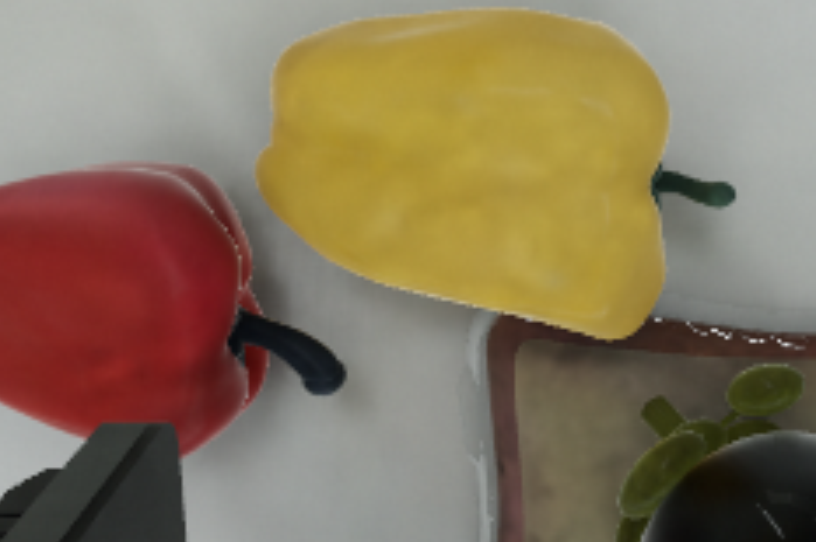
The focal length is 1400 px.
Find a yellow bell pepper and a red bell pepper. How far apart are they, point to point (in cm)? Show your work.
Yellow bell pepper: at (362, 145), depth ≈ 27.9 cm
Red bell pepper: at (61, 312), depth ≈ 28.1 cm
Offset across the image ≈ 6.9 cm
Depth offset = 28.1 − 27.9 = 0.2 cm
Straight-line distance = √(offset across the image² + depth offset²) = √(6.9² + 0.2²) = 6.9 cm
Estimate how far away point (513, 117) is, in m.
0.268
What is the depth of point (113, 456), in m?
0.135
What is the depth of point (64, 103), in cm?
33.5
